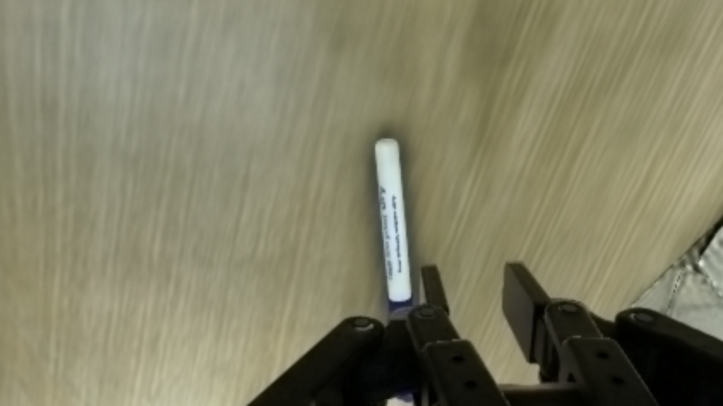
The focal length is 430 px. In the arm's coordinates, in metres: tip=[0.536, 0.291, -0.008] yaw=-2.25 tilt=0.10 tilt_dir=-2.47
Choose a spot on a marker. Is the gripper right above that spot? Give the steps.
Marker: pixel (396, 257)
Going straight down, the gripper lands at: (445, 245)
Gap right in the image ≈ -0.027 m
Gap up in the image ≈ 0.000 m
Image right, in the arm's axes = (cos(yaw), sin(yaw)) = (cos(-2.25), sin(-2.25)) = (-0.628, -0.778)
Image up, in the arm's axes = (-sin(yaw), cos(yaw)) = (0.778, -0.628)
Move = gap right × image right + gap up × image up = -0.027 × (-0.628, -0.778) + 0.000 × (0.778, -0.628) = (0.017, 0.021) m
Goal = tip + move = (0.536, 0.291) + (0.017, 0.021) = (0.553, 0.312) m
Distance to move = √(0.017² + 0.021²) = 0.027 m
Lined up (within 0.02 m)? 0.027 ≥ 0.02, so no
